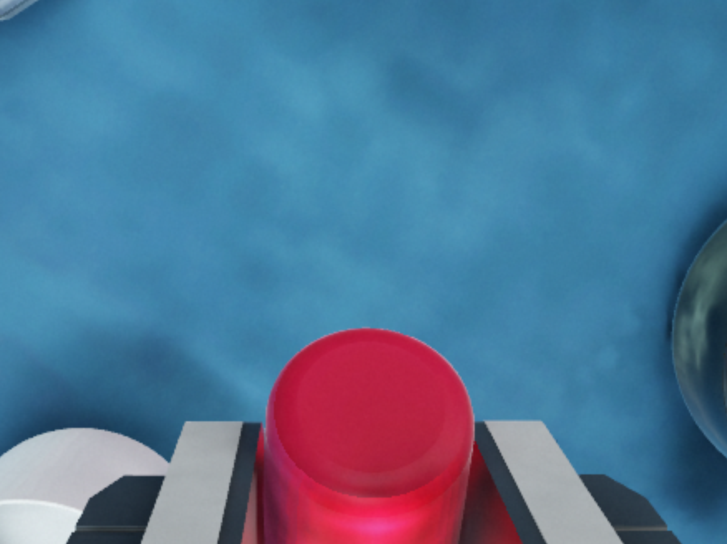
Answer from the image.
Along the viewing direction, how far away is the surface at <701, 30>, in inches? 8.5 inches, roughly.
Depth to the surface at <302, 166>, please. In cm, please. 21.7 centimeters or so.
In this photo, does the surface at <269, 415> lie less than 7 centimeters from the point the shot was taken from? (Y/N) N
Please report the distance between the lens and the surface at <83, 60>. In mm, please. That's 212 millimeters.
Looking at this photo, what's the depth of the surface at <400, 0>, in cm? I'd say 21.2 centimeters.
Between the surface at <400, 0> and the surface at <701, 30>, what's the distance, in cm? My estimate is 5.6 centimeters.
